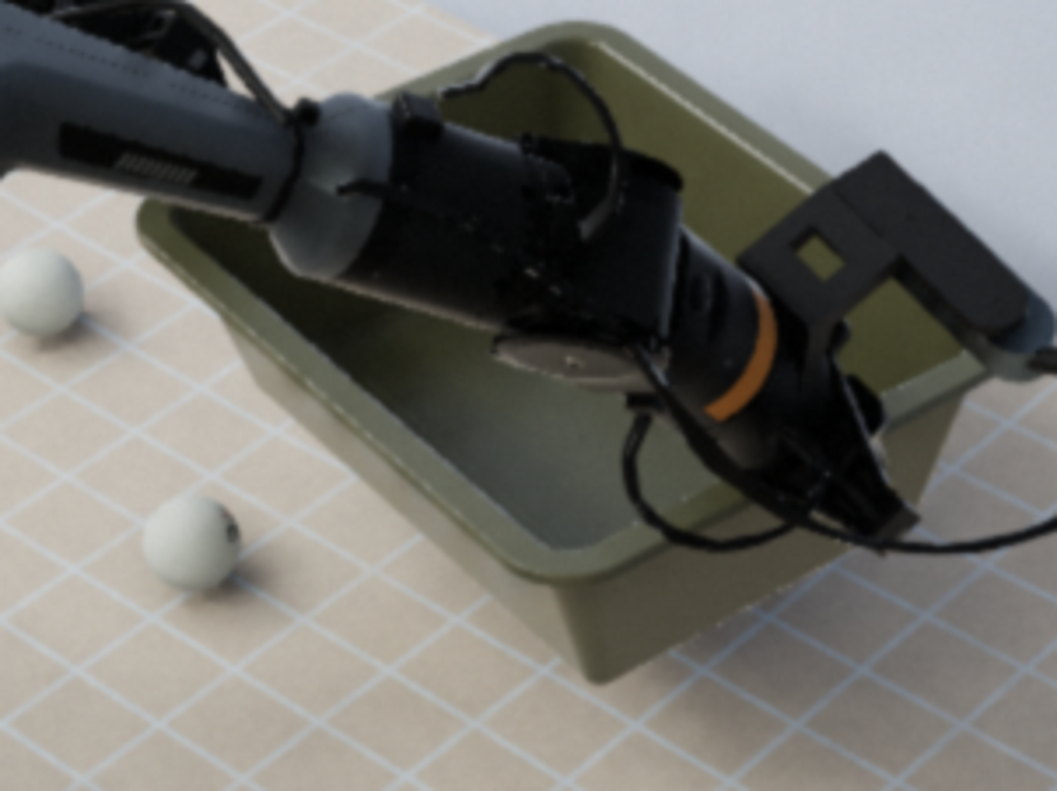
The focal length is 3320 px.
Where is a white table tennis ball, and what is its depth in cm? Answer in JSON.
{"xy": [187, 561], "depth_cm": 135.7}
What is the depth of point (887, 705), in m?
1.331
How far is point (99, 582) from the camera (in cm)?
138.6
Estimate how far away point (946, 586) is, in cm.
138.6
